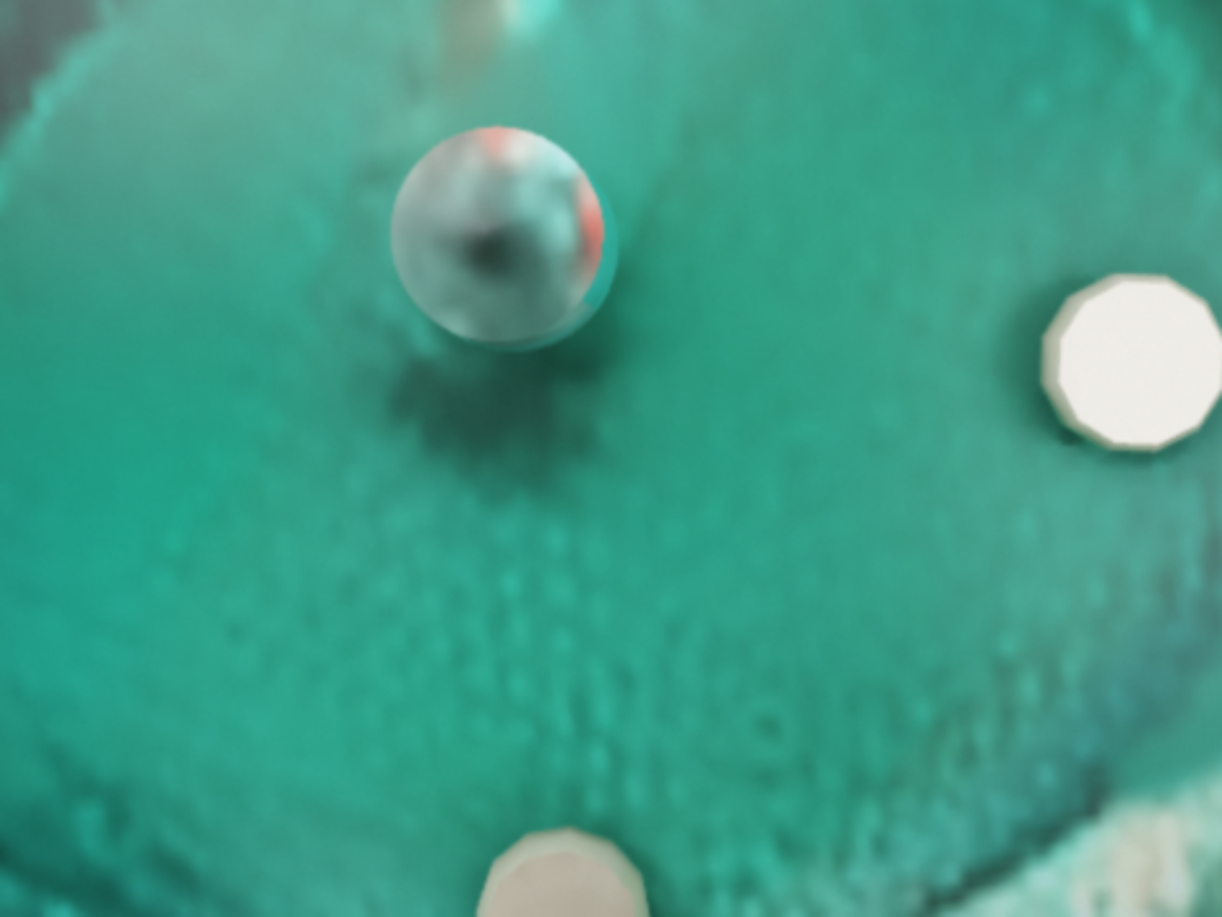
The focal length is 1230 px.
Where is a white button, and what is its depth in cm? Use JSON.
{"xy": [1093, 373], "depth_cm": 11.0}
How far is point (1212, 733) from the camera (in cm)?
11.7
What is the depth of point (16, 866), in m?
0.121
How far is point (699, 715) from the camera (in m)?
0.118
